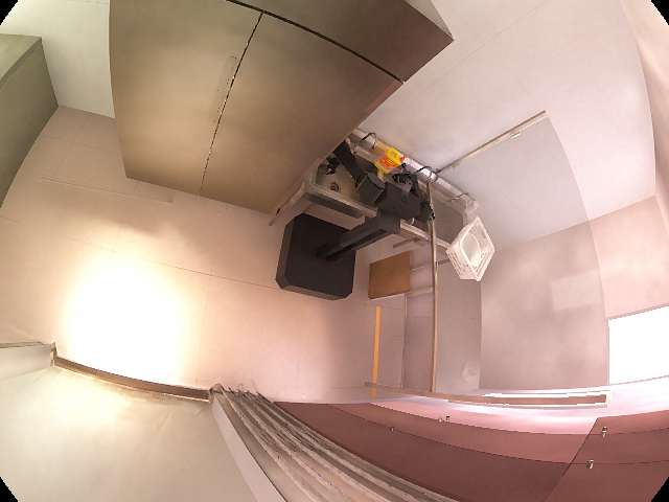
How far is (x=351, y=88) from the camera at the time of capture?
3.302 feet

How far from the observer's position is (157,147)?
1338 millimetres

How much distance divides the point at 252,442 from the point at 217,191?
160.2 cm

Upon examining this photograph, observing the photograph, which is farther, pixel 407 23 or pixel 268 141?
pixel 268 141

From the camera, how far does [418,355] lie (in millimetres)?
1987

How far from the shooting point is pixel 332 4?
25.63 inches

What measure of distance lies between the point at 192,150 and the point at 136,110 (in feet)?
1.386

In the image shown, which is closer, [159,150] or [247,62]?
[247,62]

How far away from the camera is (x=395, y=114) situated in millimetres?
1747

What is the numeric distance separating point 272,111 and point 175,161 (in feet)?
2.592

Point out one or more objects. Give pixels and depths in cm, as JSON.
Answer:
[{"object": "brown rectangular panel", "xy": [391, 277], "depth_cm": 246.5}, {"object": "yellow dish soap bottle", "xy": [388, 164], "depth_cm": 202.1}]

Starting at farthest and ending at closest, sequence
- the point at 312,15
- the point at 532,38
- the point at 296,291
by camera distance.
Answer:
the point at 296,291 > the point at 532,38 > the point at 312,15

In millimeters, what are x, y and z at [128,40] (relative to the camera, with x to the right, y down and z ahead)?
(-820, -836, 656)

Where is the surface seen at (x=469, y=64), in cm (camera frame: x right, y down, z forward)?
(79.9, -110.2, 124.8)

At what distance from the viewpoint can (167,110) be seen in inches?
42.25

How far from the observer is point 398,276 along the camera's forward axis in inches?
94.06

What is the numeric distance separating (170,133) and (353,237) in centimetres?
126.4

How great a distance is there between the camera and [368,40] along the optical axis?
30.75 inches
